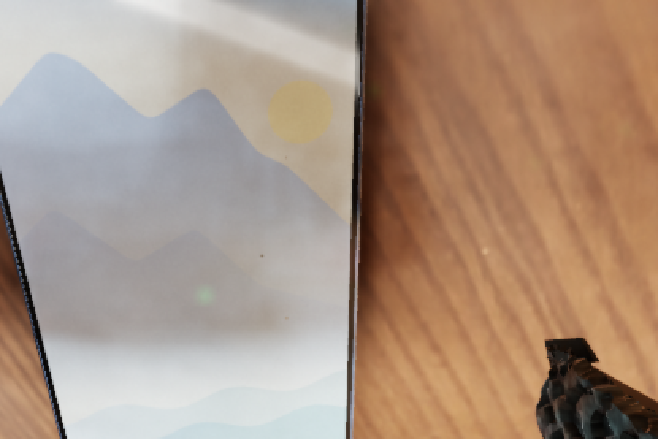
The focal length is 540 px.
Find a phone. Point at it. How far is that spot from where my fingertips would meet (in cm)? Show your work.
Where the fingertips would meet: at (267, 402), depth ~ 9.5 cm
Phone: at (235, 59), depth ~ 10.3 cm
Ahead = object depth - fingertip depth = 10.3 - 9.5 = 0.8 cm
Right of the fingertips ~ -0.6 cm
Down from the fingertips ~ -6.2 cm
Distance = sqrt(ahead**2 + right**2 + down**2) = sqrt(0.8**2 + (-0.6)**2 + (-6.2)**2) = 6.3 cm
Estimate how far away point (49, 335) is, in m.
0.125
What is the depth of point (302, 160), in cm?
11.2
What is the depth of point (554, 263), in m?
0.136
